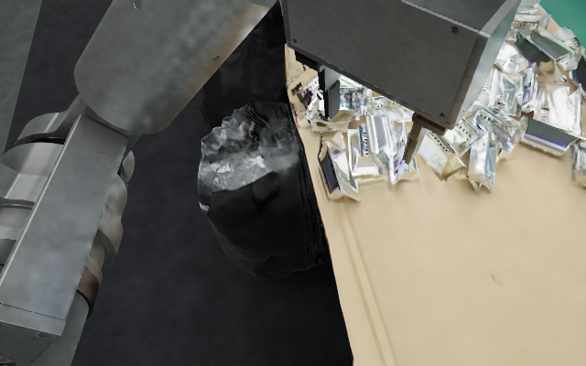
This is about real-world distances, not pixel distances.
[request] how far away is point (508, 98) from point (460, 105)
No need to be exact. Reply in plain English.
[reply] It's about 27 centimeters.
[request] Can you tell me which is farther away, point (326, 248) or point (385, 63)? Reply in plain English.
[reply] It would be point (326, 248).
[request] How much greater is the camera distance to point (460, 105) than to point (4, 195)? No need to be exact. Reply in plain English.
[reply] I'd say 6 centimeters.
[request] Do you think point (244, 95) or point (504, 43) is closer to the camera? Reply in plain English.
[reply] Point (504, 43) is nearer the lens.
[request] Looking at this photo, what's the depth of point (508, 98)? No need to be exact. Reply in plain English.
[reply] I'd say 50 centimeters.
